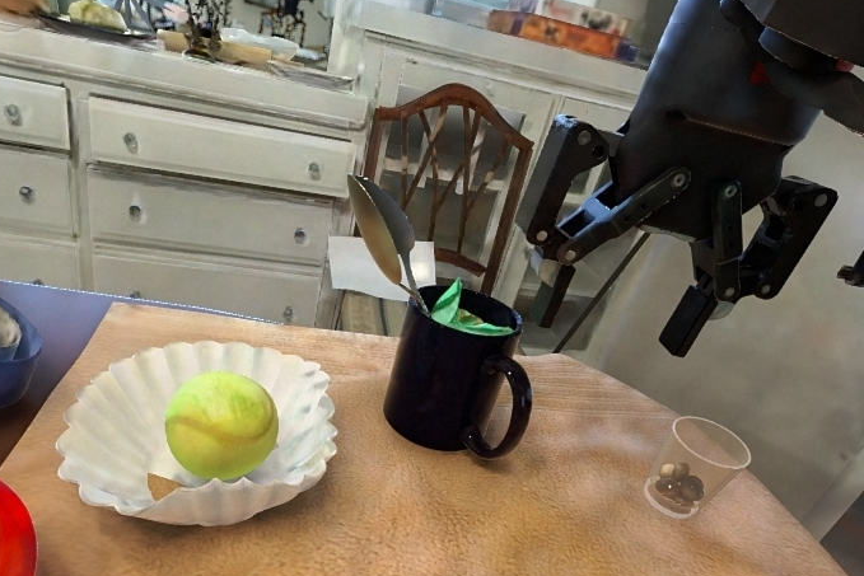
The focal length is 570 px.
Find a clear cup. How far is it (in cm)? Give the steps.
Position in the image: (696, 443)
Opposite edges: (650, 503), (725, 428)
Span in the image = sqrt((725 - 650)**2 + (503 - 428)**2) = 106 px
Actual span ~ 7.2 cm
Distance = focal length * actual span / span in the image = 570 * 7.2 / 106 = 38.7 cm
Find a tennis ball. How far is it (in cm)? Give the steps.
Position in the image: (216, 418)
Opposite edges: (165, 425), (278, 425)
Span in the image = 278 - 165 = 113 px
Actual span ~ 6.1 cm
Distance = focal length * actual span / span in the image = 570 * 6.1 / 113 = 30.8 cm
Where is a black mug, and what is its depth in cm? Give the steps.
Position in the image: (424, 383)
Opposite edges: (446, 451), (485, 293)
Span in the image = sqrt((485 - 446)**2 + (451 - 293)**2) = 163 px
Actual span ~ 12.1 cm
Distance = focal length * actual span / span in the image = 570 * 12.1 / 163 = 42.3 cm
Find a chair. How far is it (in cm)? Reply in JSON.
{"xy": [381, 115], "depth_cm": 141.2}
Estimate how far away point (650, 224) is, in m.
0.28
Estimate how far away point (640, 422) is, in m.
0.50
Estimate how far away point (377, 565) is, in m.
0.31
